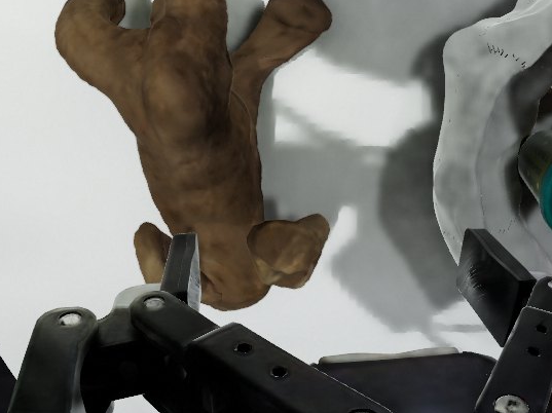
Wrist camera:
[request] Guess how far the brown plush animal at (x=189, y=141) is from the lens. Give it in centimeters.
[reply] 18.4
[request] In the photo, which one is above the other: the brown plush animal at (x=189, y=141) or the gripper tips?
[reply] the brown plush animal at (x=189, y=141)
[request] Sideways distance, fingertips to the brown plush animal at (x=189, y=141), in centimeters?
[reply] 4.7 to the left
